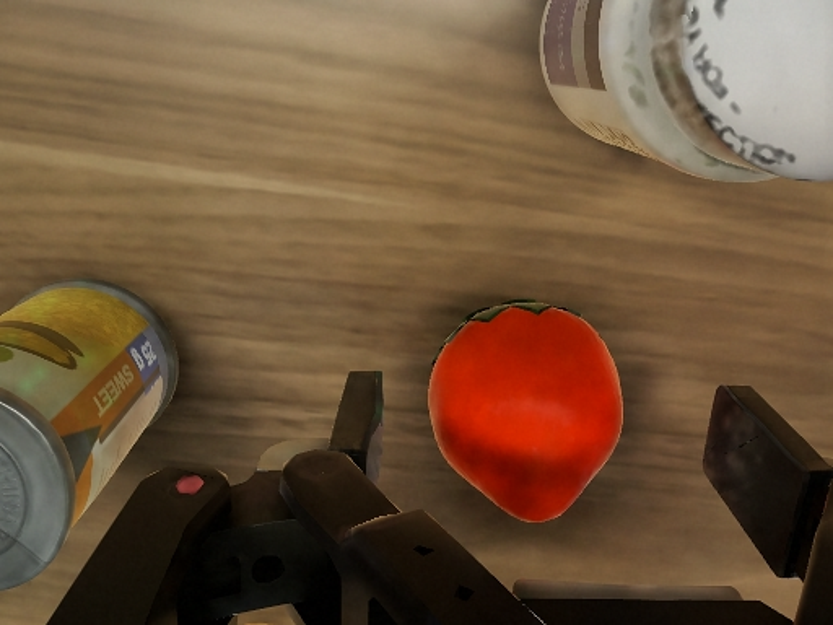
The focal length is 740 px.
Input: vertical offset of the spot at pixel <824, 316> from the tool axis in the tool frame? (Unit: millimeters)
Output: Up 11 mm.
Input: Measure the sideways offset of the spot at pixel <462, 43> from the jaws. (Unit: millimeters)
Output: Left 17 mm.
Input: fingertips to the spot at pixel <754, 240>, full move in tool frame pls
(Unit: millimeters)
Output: Right 55 mm, up 31 mm, forward 25 mm.
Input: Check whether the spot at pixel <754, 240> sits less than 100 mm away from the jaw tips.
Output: Yes.
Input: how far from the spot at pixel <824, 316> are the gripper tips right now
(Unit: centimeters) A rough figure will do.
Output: 8 cm.
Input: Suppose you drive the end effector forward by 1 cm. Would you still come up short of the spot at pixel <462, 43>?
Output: Yes.
